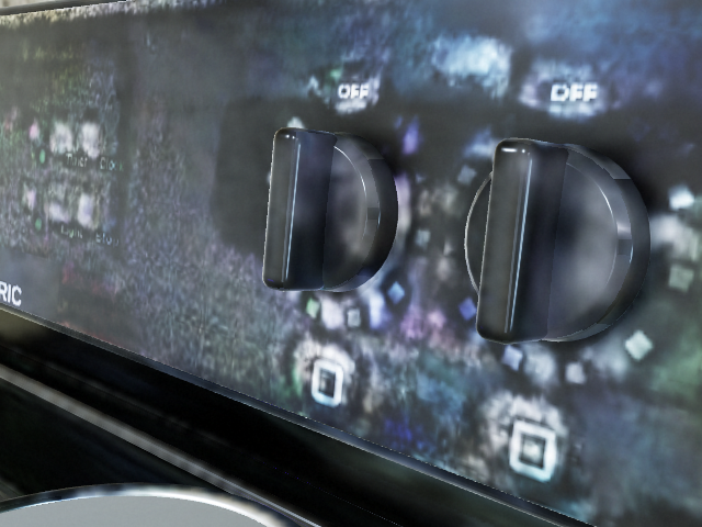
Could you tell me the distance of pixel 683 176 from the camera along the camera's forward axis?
0.196 metres

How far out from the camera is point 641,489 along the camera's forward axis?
0.203m

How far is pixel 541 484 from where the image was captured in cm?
22.2

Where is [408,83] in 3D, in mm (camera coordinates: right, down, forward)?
(16, -50, 251)

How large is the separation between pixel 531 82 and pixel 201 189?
13.7cm

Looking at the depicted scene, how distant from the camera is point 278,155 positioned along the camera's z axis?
0.819 feet

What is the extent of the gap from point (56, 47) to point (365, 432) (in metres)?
0.231

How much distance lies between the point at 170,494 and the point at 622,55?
0.752 feet

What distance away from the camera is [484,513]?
292 mm

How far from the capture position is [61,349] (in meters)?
0.487

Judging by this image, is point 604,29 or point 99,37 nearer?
point 604,29

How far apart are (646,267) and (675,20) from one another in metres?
0.054

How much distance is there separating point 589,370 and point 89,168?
0.237 m

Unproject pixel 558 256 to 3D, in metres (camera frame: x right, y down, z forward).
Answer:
(0.047, -0.002, 0.205)

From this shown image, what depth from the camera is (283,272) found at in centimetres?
25.0

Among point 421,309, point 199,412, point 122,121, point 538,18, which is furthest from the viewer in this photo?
point 199,412

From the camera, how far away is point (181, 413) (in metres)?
0.415

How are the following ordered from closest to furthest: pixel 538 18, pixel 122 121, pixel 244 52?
pixel 538 18 < pixel 244 52 < pixel 122 121

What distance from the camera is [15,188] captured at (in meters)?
0.417

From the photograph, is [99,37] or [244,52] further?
[99,37]

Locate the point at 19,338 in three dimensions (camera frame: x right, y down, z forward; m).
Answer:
(-0.192, 0.044, 0.524)

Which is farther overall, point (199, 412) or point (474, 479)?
point (199, 412)

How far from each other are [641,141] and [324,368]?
4.67 inches
